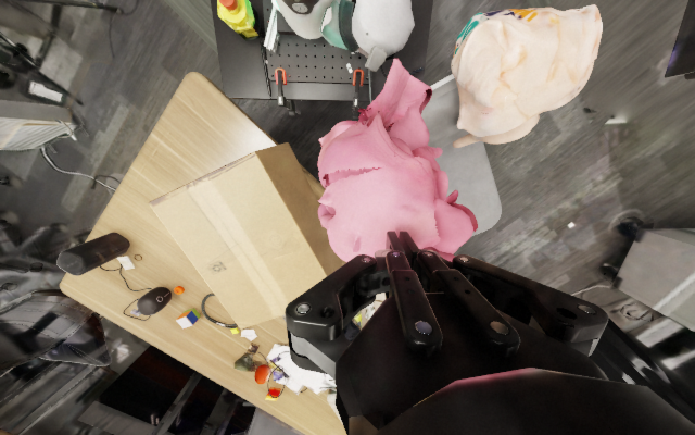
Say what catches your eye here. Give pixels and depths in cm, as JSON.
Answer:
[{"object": "pink shirt", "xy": [366, 168], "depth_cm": 19.9}, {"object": "black cylinder", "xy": [72, 262], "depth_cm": 73.3}, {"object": "red orange ball", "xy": [264, 376], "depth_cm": 104.7}, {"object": "peach cloth", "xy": [515, 73], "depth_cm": 32.8}]

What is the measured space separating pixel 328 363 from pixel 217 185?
57.6 cm

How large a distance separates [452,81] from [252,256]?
62.1 cm

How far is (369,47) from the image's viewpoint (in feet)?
1.633

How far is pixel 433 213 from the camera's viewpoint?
17.6 cm

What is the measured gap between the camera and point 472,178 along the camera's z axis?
905 mm

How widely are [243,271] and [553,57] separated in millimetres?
790

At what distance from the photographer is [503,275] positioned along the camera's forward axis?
0.105 metres

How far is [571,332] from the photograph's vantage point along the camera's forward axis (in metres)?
0.078

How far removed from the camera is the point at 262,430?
49.11 inches

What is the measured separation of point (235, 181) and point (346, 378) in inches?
22.13

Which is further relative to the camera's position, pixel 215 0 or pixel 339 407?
pixel 215 0

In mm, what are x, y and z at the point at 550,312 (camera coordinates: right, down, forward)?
(79, 37, 83)

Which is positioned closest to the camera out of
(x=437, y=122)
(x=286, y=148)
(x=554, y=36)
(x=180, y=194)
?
(x=554, y=36)

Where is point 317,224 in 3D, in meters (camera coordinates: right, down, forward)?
(-0.100, 0.024, 0.710)

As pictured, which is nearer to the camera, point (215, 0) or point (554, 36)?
point (554, 36)

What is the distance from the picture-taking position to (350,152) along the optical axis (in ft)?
0.678

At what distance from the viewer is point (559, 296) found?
91 mm
